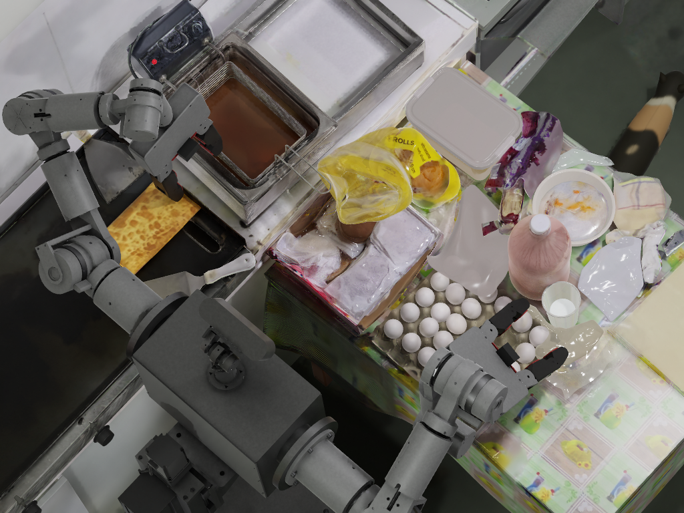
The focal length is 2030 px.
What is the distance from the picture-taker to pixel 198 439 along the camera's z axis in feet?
13.087

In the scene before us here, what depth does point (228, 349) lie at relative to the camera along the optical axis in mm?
3680

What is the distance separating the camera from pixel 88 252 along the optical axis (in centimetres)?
394.4

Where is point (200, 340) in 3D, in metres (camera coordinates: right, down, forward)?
(-0.266, 0.157, 3.811)

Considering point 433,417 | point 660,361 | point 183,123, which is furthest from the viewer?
point 660,361

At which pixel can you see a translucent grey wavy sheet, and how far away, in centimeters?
(483, 258), 440.9 centimeters

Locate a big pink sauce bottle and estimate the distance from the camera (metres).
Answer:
(529, 254), 4.218 metres

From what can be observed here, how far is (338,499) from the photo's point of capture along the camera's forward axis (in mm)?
3741

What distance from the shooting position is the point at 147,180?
170.75 inches

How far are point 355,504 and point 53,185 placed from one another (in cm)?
88.1

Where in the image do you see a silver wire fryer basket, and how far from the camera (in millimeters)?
[238, 72], 4440 millimeters

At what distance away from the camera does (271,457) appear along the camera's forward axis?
148.68 inches

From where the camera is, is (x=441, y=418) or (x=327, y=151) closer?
(x=441, y=418)

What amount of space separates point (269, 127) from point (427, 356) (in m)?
0.609

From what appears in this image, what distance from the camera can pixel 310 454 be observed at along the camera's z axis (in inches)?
148.24

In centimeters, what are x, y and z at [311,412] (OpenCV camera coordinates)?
(-5.7, 29.1, 379.3)

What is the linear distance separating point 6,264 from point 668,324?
142.0 centimetres

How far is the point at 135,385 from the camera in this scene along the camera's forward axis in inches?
165.82

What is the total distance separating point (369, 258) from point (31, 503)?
0.906 m

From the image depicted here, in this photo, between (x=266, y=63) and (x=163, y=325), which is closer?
(x=163, y=325)
